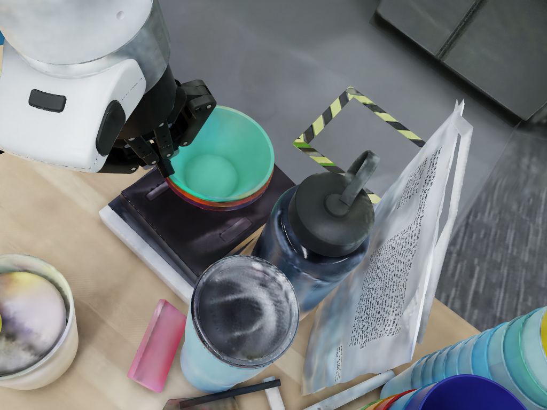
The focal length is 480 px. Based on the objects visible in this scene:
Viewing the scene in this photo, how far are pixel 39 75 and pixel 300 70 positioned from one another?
2.042 metres

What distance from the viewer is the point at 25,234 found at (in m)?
0.535

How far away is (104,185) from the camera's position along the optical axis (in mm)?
586

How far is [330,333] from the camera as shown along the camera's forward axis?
47.9cm

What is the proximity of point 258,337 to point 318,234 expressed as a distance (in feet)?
0.302

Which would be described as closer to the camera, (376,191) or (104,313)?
(104,313)

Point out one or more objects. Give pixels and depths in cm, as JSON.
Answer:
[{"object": "white printed bag", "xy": [362, 339], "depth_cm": 39.8}, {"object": "light blue tumbler", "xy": [205, 367], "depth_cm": 39.2}, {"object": "water bottle", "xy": [337, 224], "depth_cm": 39.2}, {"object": "book", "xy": [163, 266], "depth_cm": 53.7}]

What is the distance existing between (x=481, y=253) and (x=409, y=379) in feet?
5.526

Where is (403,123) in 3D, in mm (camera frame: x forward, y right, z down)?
(2233, 599, -378)

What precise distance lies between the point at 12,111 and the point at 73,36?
6.2cm

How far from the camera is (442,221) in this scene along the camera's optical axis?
6.613ft

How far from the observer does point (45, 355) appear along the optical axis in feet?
1.282

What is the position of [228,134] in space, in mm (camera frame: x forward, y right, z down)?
(552, -51, -80)

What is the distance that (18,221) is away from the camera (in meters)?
0.540

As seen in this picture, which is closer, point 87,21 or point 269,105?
point 87,21

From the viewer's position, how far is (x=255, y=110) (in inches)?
80.23

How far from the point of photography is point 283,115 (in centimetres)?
206.8

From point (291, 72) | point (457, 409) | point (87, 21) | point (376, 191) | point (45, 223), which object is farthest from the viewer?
point (291, 72)
